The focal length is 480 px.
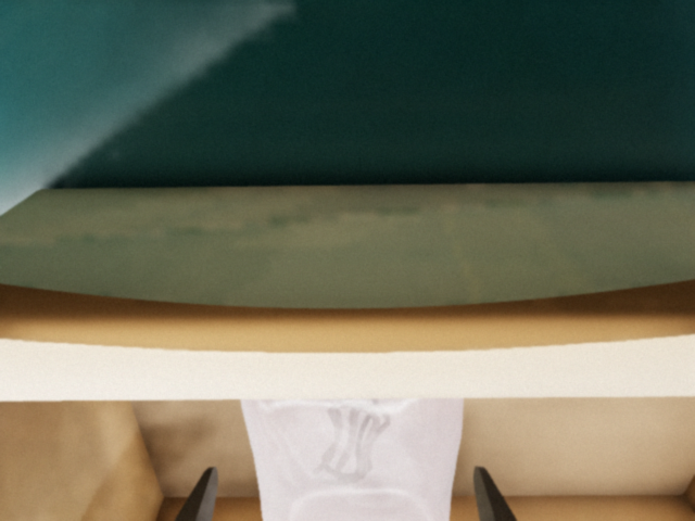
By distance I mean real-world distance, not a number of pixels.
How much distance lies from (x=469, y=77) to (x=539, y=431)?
3.72 inches

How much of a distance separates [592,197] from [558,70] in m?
0.024

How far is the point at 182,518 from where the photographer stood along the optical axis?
9.5 centimetres

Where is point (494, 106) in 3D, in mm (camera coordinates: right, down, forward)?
(27, -28, 88)

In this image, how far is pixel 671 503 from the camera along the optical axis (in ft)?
0.460

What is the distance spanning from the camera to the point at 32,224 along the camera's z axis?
0.082 meters

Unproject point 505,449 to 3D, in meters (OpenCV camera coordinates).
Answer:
(0.044, 0.053, 0.133)

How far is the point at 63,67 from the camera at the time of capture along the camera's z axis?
0.278 ft

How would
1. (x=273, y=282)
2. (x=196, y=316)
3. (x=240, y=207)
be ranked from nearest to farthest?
(x=196, y=316), (x=273, y=282), (x=240, y=207)

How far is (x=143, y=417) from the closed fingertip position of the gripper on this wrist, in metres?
0.056

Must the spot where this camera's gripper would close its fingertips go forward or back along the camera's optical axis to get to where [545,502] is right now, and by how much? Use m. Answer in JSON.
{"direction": "forward", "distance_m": 0.030}

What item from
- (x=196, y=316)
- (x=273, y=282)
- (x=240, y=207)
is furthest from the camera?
(x=240, y=207)

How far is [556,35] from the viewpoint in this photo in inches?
3.22

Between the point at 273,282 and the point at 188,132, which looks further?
the point at 188,132

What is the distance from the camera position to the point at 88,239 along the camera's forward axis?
0.251ft

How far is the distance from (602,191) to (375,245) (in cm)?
4.8

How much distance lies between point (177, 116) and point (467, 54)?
54 mm

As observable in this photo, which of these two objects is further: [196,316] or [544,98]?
[544,98]

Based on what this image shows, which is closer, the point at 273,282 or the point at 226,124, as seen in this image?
the point at 273,282

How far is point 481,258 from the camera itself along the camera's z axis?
2.73 inches

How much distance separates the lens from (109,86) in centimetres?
8.6

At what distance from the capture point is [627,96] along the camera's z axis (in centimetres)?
8.7

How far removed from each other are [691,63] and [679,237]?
34 mm

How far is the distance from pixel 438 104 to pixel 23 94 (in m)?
0.076

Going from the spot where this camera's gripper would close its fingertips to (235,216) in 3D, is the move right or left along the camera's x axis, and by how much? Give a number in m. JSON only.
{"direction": "left", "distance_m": 0.019}

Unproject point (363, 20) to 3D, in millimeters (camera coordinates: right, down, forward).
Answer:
(3, -41, 81)

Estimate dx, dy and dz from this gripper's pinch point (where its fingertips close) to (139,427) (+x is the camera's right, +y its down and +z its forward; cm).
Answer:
(-5.5, -0.2, 1.7)
